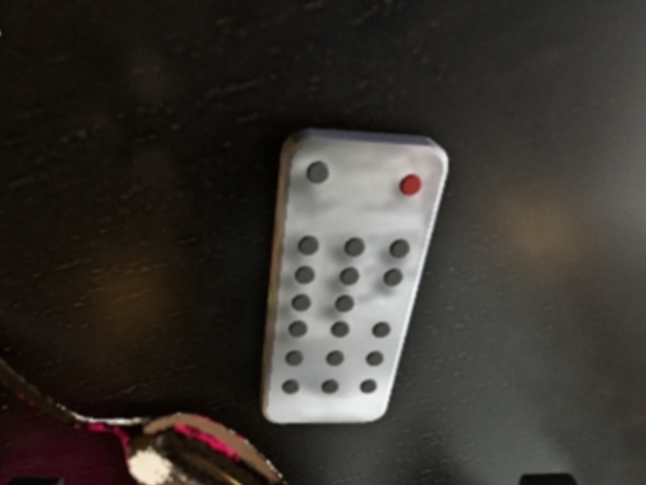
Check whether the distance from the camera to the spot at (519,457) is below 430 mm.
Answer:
yes
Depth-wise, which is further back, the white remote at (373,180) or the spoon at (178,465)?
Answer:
spoon
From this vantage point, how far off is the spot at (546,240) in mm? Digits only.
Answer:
159
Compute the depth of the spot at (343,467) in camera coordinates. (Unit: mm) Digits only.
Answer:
196
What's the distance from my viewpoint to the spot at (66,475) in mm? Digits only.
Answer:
175
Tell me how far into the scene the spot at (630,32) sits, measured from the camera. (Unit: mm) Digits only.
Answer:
132
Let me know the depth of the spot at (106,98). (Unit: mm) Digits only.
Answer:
117
